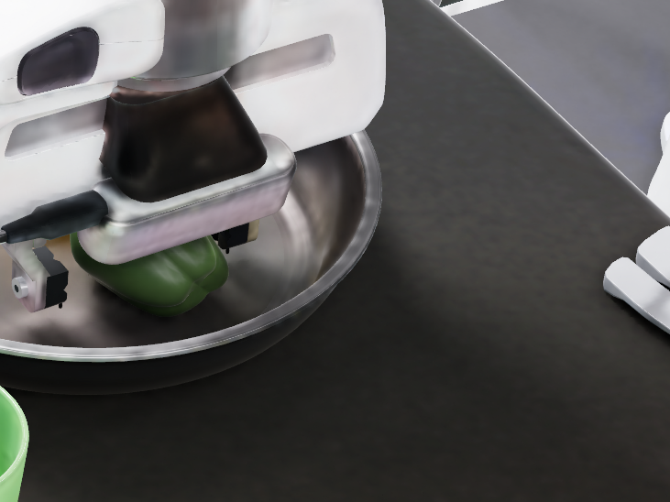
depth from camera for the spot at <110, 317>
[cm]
127
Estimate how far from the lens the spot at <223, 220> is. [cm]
122
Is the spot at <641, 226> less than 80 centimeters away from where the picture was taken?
No.
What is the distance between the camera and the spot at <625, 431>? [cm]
125
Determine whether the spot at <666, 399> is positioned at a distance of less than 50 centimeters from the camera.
No.
